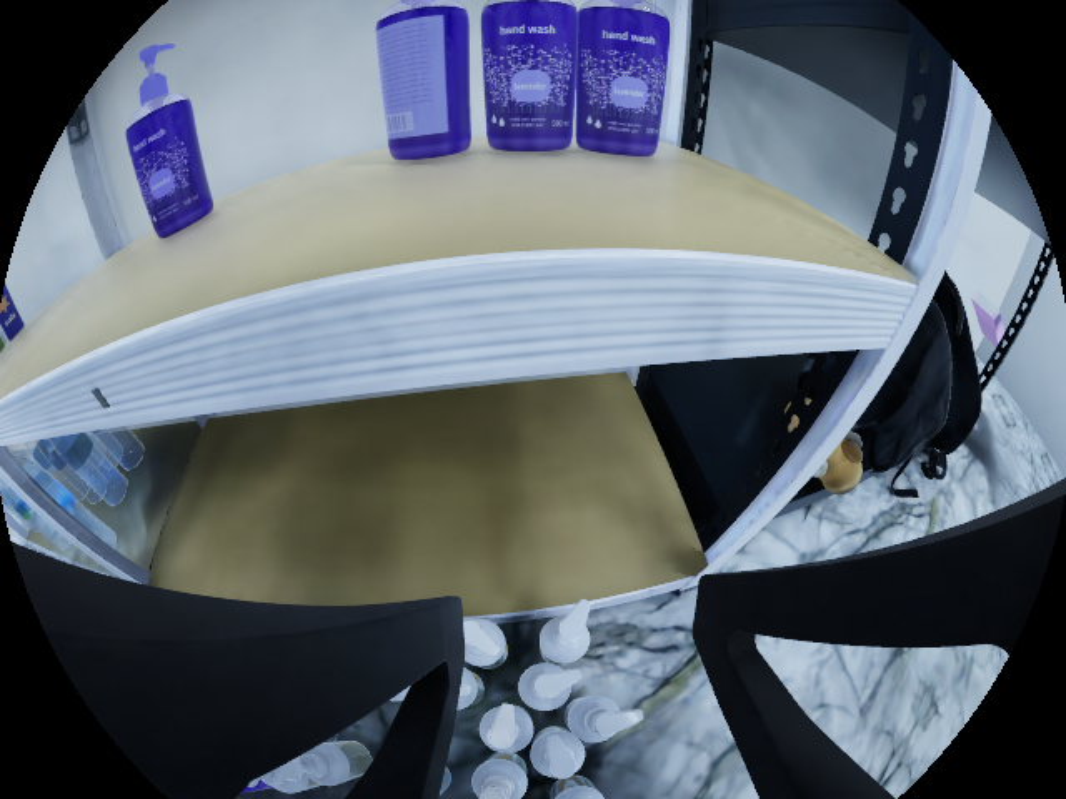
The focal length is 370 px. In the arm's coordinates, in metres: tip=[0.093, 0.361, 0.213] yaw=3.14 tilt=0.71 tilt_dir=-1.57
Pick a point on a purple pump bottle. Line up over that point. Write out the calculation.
Purple pump bottle: at (423, 72)
Where the gripper would land: (544, 678)
Error right in the picture ≈ -0.084 m
Error up in the picture ≈ 0.279 m
Picture right, in the arm's axes = (cos(yaw), sin(yaw)) = (cos(3.14), sin(3.14)) = (-1.000, 0.002)
Picture up, in the arm's axes = (-sin(yaw), cos(yaw)) = (-0.002, -1.000)
Move = error right * picture right + error up * picture up = -0.084 * (-1.000, 0.002) + 0.279 * (-0.002, -1.000) = (0.083, -0.279) m
Goal = tip + move = (0.093, 0.361) + (0.083, -0.279) = (0.176, 0.082) m
Distance to move = sqrt(0.083^2 + (-0.279)^2) = 0.291 m
Lined up before moving (within 0.02 m)? 0.291 >= 0.02, so no
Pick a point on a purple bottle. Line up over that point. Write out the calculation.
Purple bottle: at (603, 100)
Where the gripper would land: (544, 678)
Error right in the picture ≈ 0.045 m
Error up in the picture ≈ 0.293 m
Picture right, in the arm's axes = (cos(yaw), sin(yaw)) = (cos(3.14), sin(3.14)) = (-1.000, 0.002)
Picture up, in the arm's axes = (-sin(yaw), cos(yaw)) = (-0.002, -1.000)
Move = error right * picture right + error up * picture up = 0.045 * (-1.000, 0.002) + 0.293 * (-0.002, -1.000) = (-0.046, -0.293) m
Goal = tip + move = (0.093, 0.361) + (-0.046, -0.293) = (0.047, 0.068) m
Distance to move = sqrt((-0.046)^2 + (-0.293)^2) = 0.297 m
Lined up before moving (within 0.02 m)? 0.297 >= 0.02, so no
